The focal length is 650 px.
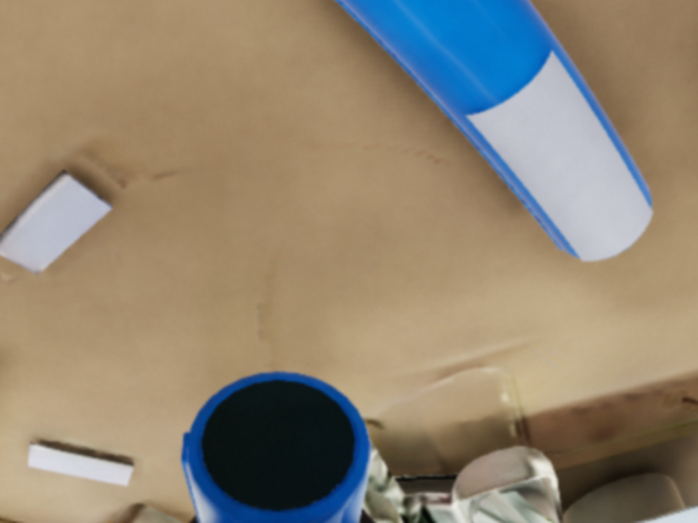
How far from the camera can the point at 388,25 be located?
0.087 meters

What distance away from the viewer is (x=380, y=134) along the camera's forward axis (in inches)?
4.83

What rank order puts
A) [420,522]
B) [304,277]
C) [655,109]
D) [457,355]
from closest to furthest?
1. [655,109]
2. [304,277]
3. [457,355]
4. [420,522]

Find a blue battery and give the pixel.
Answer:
[292, 507]

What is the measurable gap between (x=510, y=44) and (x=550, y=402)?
13.1 centimetres

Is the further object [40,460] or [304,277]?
[40,460]

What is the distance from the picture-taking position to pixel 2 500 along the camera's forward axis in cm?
20.2

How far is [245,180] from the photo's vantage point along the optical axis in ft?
0.414

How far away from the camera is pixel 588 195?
10.7 centimetres

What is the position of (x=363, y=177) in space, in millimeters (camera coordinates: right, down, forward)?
(3, -17, 129)

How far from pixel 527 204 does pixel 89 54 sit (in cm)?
8.3

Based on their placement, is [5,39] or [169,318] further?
[169,318]

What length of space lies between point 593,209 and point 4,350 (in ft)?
0.462

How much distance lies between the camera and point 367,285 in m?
0.149

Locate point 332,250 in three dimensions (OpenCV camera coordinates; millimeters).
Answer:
(-4, -2, 141)

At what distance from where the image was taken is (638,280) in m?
0.158

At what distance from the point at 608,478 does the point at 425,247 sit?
0.498 ft

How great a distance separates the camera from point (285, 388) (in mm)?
78
